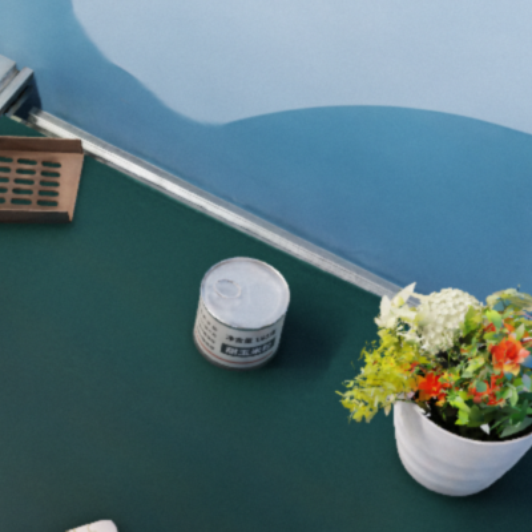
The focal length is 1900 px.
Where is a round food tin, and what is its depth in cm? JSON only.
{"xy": [250, 305], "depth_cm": 157.3}
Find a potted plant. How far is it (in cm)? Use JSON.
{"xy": [502, 371], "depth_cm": 143.9}
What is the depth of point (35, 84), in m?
1.804
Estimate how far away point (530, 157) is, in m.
1.559
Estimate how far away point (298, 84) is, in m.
1.631
